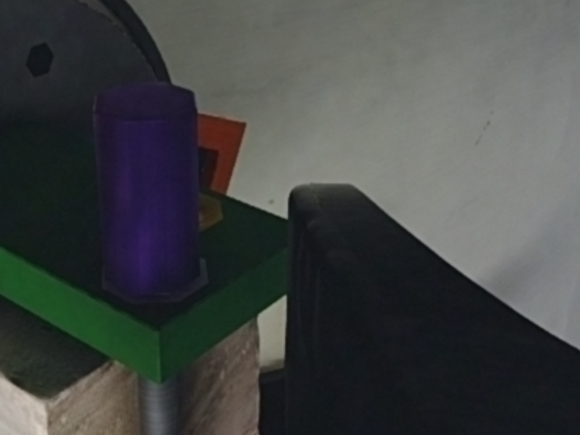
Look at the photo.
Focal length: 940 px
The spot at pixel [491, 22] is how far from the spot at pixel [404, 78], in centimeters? 9.5 cm.
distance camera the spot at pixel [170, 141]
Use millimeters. 114 mm.
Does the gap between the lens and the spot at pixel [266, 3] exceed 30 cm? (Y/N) Y.
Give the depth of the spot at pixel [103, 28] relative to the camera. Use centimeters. 18.3 cm.
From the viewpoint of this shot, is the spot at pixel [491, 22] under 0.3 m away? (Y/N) N.
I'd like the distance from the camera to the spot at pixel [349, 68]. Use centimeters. 42.9 cm.
